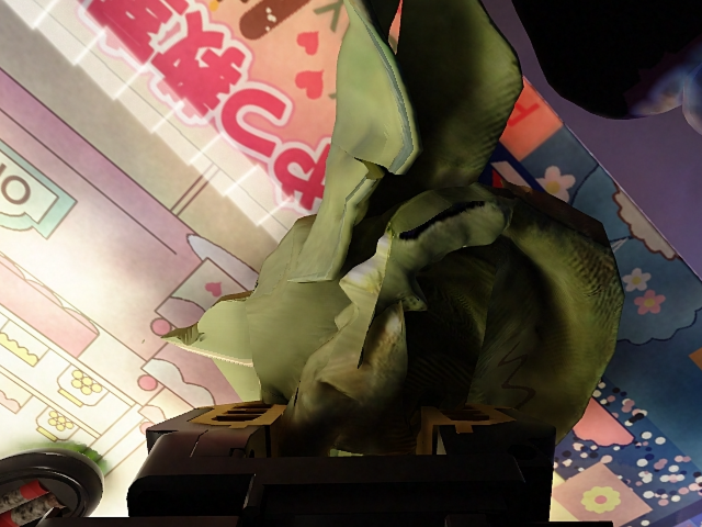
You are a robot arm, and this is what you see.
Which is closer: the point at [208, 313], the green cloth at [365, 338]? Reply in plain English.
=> It looks like the green cloth at [365, 338] is nearer.
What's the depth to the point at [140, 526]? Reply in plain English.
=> The camera is 9.8 centimetres from the point at [140, 526].
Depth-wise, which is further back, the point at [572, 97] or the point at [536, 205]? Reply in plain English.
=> The point at [572, 97] is deeper.
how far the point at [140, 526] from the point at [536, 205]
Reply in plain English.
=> About 12.5 centimetres apart.
